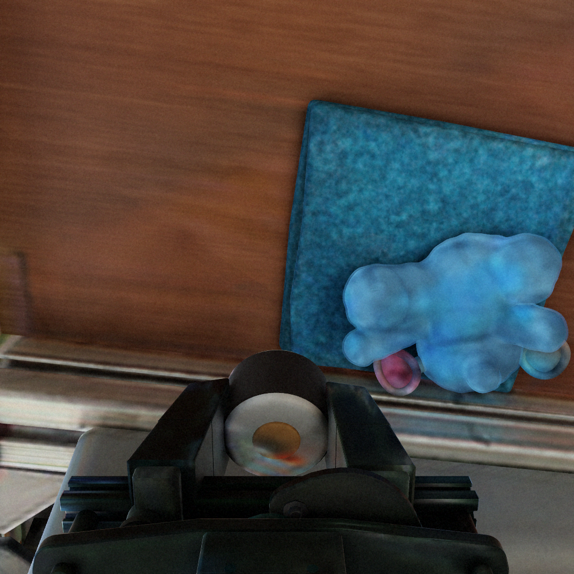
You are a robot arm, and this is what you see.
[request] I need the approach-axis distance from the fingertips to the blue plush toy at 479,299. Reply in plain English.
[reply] Roughly 3.4 cm.
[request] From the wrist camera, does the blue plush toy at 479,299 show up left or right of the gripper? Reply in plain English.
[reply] It's right for the blue plush toy at 479,299.
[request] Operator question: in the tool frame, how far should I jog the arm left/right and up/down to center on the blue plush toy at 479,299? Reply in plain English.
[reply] Shift 6.9 cm to the right and 2.4 cm up.
